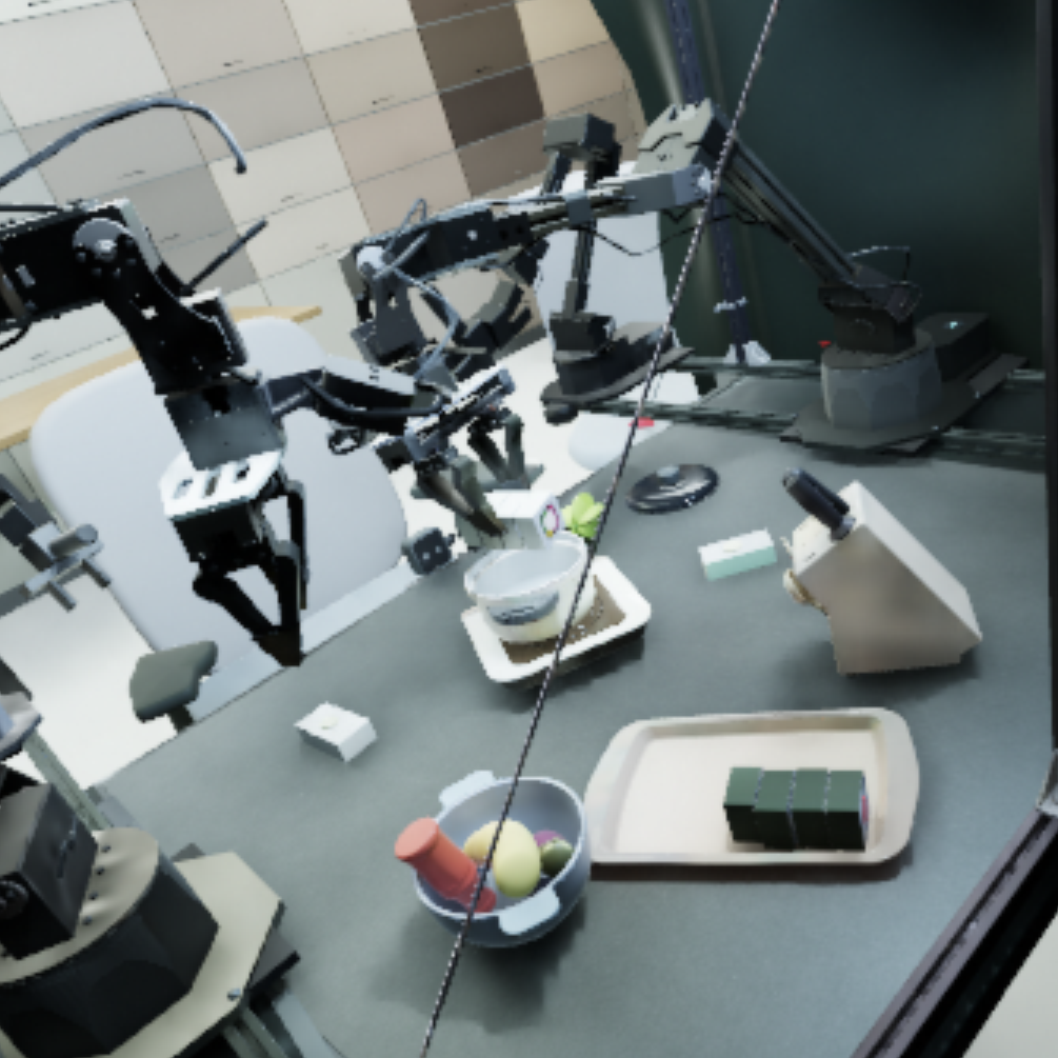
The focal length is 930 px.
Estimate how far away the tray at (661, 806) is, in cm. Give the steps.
True size: about 23.4 cm
Opposite edges: (587, 786), (919, 786)
Size in the image = 919 - 587 = 332 px
Distance = focal length * true size / size in the image = 930 * 23.4 / 332 = 65.5 cm
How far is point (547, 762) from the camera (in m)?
0.745
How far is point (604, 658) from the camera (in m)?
0.850
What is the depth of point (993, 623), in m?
0.748
